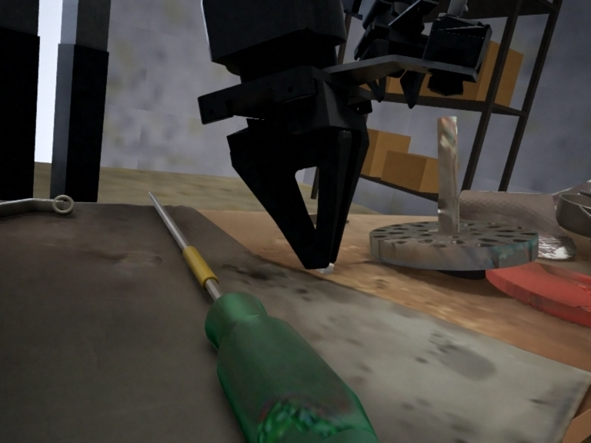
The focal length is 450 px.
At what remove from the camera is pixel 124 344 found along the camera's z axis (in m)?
0.17

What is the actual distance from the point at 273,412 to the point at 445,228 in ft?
0.94

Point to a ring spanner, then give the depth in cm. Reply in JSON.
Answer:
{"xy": [8, 208], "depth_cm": 28.8}

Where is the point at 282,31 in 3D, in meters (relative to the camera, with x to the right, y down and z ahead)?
(-0.006, -0.092, 0.216)

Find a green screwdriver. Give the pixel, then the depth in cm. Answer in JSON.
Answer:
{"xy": [262, 360], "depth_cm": 13.4}

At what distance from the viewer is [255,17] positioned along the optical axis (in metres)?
0.22

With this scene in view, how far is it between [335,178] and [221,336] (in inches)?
4.13

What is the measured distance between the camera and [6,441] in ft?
0.39

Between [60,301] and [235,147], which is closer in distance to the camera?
[60,301]

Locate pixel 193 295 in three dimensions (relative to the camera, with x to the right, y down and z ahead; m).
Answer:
(-0.052, 0.038, 0.229)

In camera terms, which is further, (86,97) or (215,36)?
(86,97)

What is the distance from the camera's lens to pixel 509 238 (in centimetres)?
33.8

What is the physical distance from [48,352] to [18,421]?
36 mm

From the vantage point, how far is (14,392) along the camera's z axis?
0.14 meters

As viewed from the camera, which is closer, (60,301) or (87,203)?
(60,301)

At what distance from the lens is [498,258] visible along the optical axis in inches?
12.27

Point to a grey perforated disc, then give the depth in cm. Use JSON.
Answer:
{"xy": [394, 245], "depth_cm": 33.8}

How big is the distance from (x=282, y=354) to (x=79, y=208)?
26.9 cm

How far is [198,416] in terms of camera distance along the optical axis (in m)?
0.14

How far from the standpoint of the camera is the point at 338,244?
264 mm
